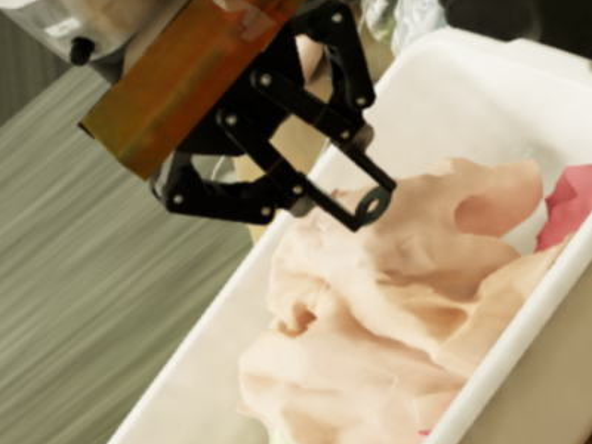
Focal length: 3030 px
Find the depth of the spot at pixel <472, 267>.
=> 1.61 metres.
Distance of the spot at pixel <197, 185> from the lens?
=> 1.47 metres.
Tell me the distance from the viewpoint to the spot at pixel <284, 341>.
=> 1.62 metres.
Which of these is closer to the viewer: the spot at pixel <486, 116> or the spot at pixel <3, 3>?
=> The spot at pixel <3, 3>.
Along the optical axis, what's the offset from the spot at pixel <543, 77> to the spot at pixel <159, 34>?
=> -0.31 metres.
